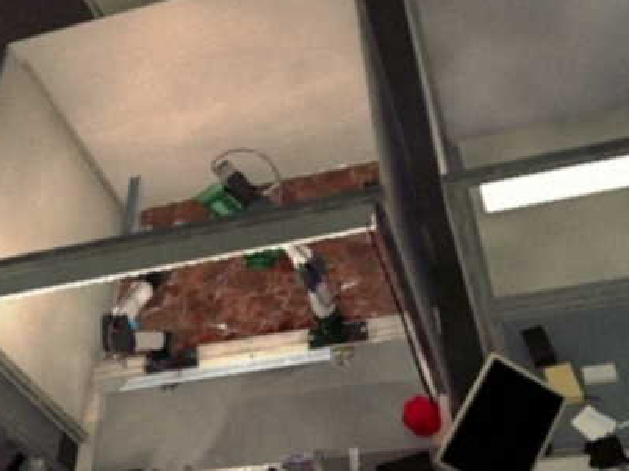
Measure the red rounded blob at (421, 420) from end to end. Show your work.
Real span ≈ 11.6 cm
Edge pixels: (421, 396), (421, 436)
Span in the image = 436 − 396 = 40 px
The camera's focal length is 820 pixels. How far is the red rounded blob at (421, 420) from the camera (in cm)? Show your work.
Depth = focal length × real span / span in the image = 820 × 11.6 / 40 = 237.8 cm
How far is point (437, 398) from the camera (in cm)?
248.1
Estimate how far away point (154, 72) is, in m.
3.018
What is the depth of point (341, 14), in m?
2.806
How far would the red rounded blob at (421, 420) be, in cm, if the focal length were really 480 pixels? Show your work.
Depth = focal length × real span / span in the image = 480 × 11.6 / 40 = 139.2 cm
